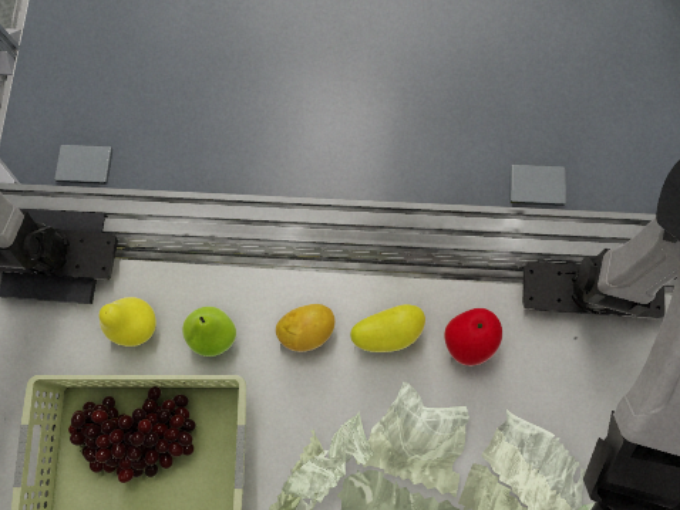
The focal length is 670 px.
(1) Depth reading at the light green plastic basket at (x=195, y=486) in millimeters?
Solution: 921
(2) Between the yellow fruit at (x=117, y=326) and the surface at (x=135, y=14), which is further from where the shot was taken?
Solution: surface at (x=135, y=14)
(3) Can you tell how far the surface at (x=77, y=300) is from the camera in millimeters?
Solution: 998
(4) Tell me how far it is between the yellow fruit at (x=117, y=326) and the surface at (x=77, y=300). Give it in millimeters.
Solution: 116
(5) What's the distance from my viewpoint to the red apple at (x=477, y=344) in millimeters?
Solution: 889
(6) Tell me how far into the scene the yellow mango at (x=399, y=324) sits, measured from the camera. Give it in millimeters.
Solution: 911
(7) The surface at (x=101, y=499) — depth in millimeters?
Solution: 924
